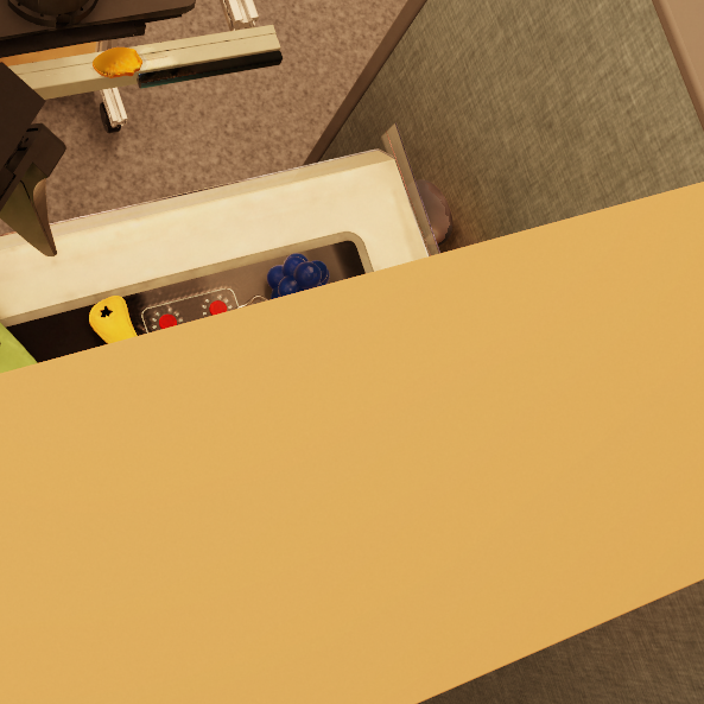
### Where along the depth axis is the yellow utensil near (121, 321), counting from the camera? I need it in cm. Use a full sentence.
The distance between the lens and the yellow utensil near (121, 321) is 69.1 cm.

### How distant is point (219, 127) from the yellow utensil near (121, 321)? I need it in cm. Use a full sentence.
The vector from the yellow utensil near (121, 321) to point (219, 127) has a length of 81.6 cm.

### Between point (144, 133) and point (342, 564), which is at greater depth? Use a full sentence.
Given point (144, 133) and point (342, 564), the farther one from the lens is point (144, 133).

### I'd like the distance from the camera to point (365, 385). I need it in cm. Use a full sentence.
By my estimate, point (365, 385) is 28.0 cm from the camera.

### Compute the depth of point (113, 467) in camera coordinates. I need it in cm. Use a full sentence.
Seen from the camera, point (113, 467) lies at a depth of 25.5 cm.

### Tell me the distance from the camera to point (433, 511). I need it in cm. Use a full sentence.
Seen from the camera, point (433, 511) lies at a depth of 27.8 cm.

